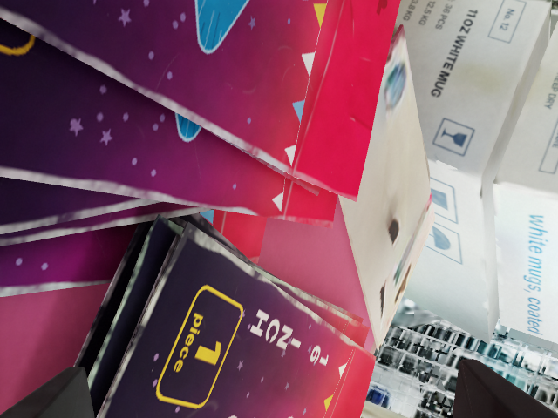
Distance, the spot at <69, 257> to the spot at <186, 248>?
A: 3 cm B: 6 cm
A

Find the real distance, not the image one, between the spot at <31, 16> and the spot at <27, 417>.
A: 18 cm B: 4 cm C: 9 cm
C

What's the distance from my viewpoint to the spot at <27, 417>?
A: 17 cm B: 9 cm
B

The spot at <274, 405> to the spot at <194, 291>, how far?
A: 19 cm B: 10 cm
B

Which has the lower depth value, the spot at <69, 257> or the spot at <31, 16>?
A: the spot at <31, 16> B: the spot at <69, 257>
A

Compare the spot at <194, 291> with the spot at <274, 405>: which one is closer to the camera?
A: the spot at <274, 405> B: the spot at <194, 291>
B

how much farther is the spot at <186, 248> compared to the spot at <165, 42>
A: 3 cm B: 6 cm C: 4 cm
A

